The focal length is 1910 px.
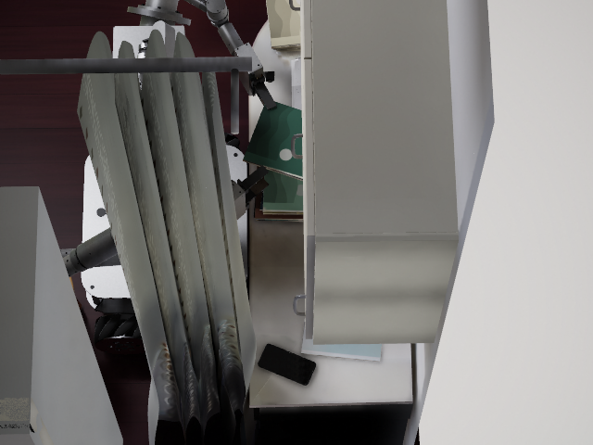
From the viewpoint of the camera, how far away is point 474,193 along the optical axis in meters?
3.561

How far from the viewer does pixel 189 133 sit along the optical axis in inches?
148.44

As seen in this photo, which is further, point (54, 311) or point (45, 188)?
point (45, 188)

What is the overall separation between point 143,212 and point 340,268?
44.2 centimetres

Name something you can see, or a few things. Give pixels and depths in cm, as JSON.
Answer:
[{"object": "black phone", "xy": [269, 362], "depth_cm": 509.5}, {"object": "wall cupboard door", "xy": [307, 135], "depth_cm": 397.2}, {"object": "reddish book", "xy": [259, 215], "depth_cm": 523.5}]

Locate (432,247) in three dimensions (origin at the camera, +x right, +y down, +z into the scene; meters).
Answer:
(0.279, 0.052, 3.929)

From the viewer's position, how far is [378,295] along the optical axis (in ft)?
13.801

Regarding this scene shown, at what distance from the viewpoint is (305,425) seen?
532.0cm

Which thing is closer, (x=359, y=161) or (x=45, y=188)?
(x=359, y=161)

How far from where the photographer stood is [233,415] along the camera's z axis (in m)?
5.702

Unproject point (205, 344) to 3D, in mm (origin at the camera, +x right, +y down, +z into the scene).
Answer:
(-244, 325, 5110)

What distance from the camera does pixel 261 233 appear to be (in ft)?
17.177

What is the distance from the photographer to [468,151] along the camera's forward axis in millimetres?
3670

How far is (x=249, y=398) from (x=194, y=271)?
24.40 inches

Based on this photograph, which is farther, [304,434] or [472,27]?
[304,434]

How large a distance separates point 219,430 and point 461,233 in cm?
214.7

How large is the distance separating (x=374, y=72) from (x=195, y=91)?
1.834 feet

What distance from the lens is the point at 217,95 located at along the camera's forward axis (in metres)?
3.406
